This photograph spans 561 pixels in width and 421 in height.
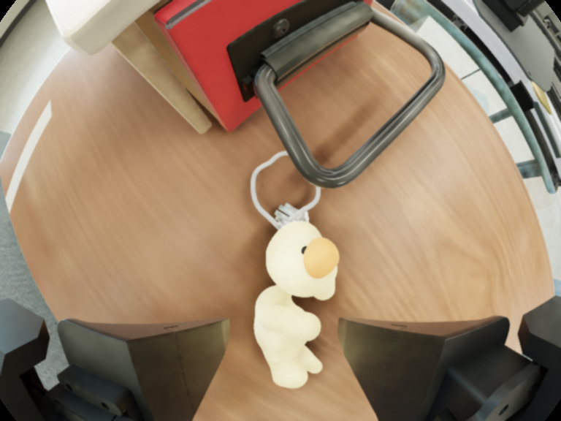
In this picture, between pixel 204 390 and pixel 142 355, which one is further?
pixel 204 390

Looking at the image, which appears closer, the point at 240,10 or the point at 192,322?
the point at 240,10

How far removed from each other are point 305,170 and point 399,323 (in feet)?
0.213

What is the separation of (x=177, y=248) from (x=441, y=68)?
0.574 feet

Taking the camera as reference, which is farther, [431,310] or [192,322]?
[431,310]

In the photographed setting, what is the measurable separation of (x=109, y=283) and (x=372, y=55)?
9.35 inches

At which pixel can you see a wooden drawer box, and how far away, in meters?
(91,33), 0.027 meters

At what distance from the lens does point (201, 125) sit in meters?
0.113

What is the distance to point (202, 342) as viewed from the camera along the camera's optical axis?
72 millimetres

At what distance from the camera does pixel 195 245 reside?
124 millimetres

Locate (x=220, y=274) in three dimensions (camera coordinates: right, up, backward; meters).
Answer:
(-0.033, -0.036, -0.124)

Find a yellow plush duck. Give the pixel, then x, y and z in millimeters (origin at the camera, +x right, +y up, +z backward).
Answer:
(281,336), at (1, -59, -98)

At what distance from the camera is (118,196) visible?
124 mm

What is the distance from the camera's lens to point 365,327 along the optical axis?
2.92 inches

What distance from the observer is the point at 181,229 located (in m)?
0.124

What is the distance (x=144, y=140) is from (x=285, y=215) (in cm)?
10.0

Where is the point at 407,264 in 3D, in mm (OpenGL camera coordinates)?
(77, -33, -124)

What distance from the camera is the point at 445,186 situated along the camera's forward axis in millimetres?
125

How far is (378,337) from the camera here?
0.213 feet
